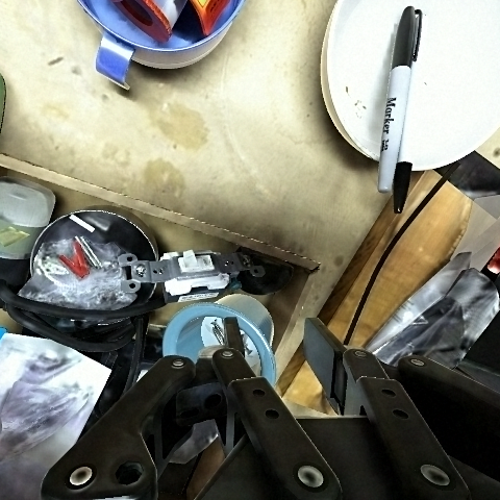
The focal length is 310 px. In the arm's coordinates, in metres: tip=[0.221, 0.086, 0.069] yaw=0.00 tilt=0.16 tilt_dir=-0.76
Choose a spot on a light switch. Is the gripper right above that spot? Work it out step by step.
Light switch: at (183, 279)
Going straight down, the gripper lands at: (235, 274)
Error right in the picture ≈ -0.043 m
Error up in the picture ≈ 0.009 m
Picture right, in the arm's axes = (cos(yaw), sin(yaw)) = (cos(0.00), sin(0.00)) = (1.000, 0.000)
Picture up, in the arm's axes = (-sin(yaw), cos(yaw)) = (0.000, 1.000)
Move = error right × picture right + error up × picture up = -0.043 × (1.000, 0.000) + 0.009 × (0.000, 1.000) = (-0.043, 0.009) m
Target = tip + move = (0.221, 0.086) + (-0.043, 0.009) = (0.178, 0.095) m
Distance to move = √((-0.043)² + 0.009²) = 0.044 m
Lined up (within 0.02 m)? 0.044 ≥ 0.02, so no
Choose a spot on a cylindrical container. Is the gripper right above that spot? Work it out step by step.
Cylindrical container: at (3, 257)
Going straight down, the gripper lands at: (235, 274)
Error right in the picture ≈ -0.157 m
Error up in the picture ≈ 0.025 m
Picture right, in the arm's axes = (cos(yaw), sin(yaw)) = (cos(0.00), sin(0.00)) = (1.000, 0.000)
Picture up, in the arm's axes = (-sin(yaw), cos(yaw)) = (0.000, 1.000)
Move = error right × picture right + error up × picture up = -0.157 × (1.000, 0.000) + 0.025 × (0.000, 1.000) = (-0.157, 0.025) m
Target = tip + move = (0.221, 0.086) + (-0.157, 0.025) = (0.064, 0.111) m
Distance to move = √((-0.157)² + 0.025²) = 0.159 m
Lined up (within 0.02 m)? 0.159 ≥ 0.02, so no
